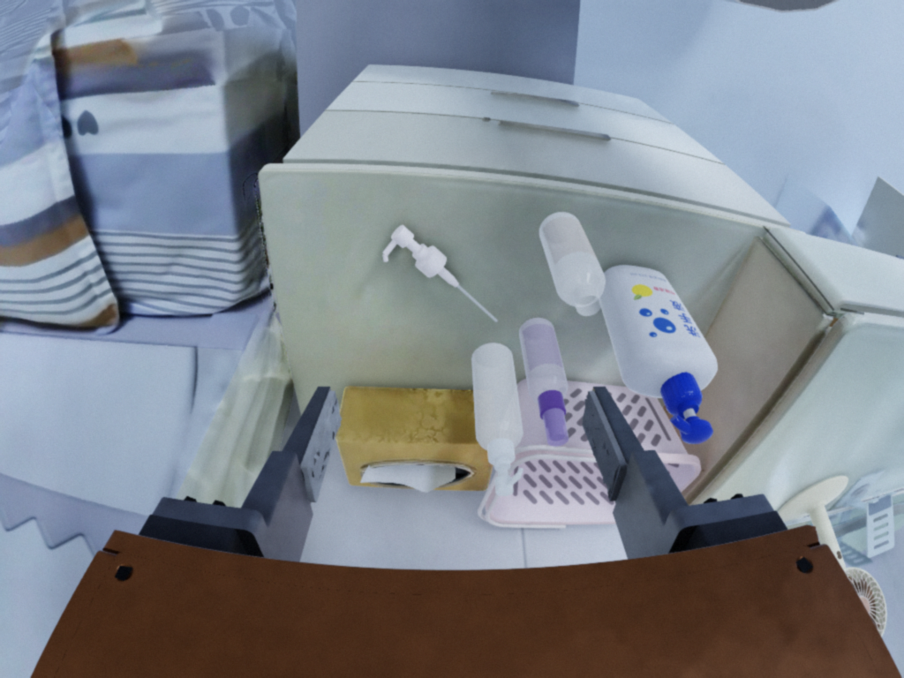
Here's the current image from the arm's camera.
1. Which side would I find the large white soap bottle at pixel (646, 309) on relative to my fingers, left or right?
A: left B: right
B
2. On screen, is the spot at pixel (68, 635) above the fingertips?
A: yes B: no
B
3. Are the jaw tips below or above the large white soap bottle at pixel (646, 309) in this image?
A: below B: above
A
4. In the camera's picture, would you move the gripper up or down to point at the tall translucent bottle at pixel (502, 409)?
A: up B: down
B
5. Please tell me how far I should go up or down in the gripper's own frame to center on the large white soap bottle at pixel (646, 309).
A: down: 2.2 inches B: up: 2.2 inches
A
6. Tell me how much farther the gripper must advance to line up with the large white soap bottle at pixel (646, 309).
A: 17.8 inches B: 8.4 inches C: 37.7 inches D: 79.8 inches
B
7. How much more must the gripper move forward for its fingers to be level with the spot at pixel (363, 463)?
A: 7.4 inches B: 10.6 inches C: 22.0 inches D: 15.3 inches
B
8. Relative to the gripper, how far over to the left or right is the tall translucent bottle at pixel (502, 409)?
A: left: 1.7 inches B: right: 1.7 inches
B
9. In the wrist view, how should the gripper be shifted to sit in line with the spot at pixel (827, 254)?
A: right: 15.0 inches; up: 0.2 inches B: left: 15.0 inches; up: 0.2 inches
A
